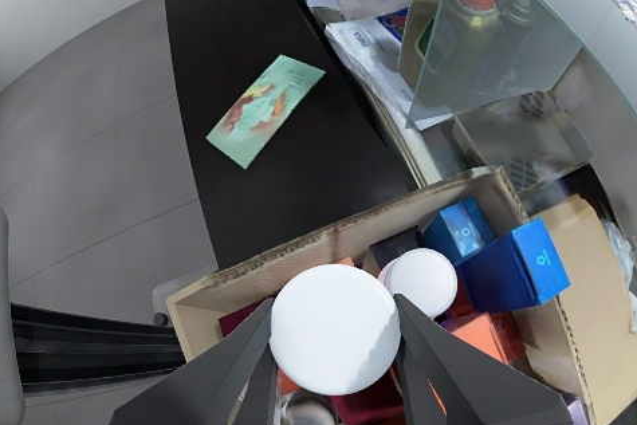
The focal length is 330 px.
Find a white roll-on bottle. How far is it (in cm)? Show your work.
Pixel: (327, 330)
Edges: (335, 264), (335, 395)
Span in the image = 395 - 264 = 131 px
Actual span ≈ 4.5 cm
Depth = focal length · actual span / span in the image = 330 · 4.5 / 131 = 11.3 cm
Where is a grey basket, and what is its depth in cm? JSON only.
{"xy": [529, 140], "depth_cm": 46.0}
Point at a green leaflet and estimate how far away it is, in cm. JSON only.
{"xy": [258, 125], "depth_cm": 44.6}
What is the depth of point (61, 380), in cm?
25.5
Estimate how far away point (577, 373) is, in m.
0.187
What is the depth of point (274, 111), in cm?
45.3
